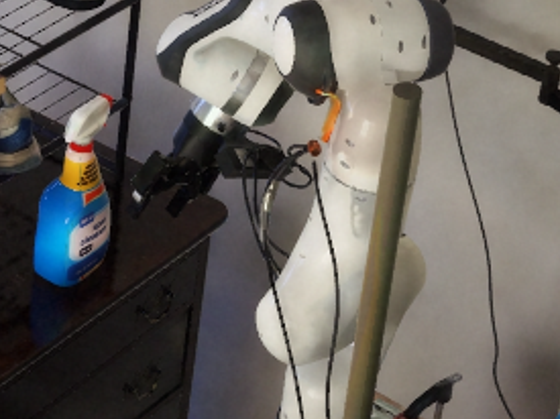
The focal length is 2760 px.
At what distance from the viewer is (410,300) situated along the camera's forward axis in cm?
339.2

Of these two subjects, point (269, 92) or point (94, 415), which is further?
point (94, 415)

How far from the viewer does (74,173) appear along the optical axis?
3.761 metres

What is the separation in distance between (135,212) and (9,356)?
26.0cm

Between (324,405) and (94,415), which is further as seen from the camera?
(94,415)

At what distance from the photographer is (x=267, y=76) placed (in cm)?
357.0

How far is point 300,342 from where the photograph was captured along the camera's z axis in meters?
3.265

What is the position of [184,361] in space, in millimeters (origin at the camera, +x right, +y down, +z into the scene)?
(-144, 228, 4148)

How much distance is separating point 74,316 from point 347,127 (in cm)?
73.7

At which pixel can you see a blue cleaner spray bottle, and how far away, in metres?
(62,226), 3.776 metres

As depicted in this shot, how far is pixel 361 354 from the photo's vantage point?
2.935 meters

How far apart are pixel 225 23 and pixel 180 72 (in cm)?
15.2

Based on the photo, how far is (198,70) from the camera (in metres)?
3.557

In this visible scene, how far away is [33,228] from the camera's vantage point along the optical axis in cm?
394.5

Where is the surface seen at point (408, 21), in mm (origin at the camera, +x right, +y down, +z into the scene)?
(149, -219, 3211)

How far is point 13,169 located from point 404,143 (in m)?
1.102

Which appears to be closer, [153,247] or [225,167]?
[225,167]

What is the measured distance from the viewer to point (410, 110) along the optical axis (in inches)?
108.96
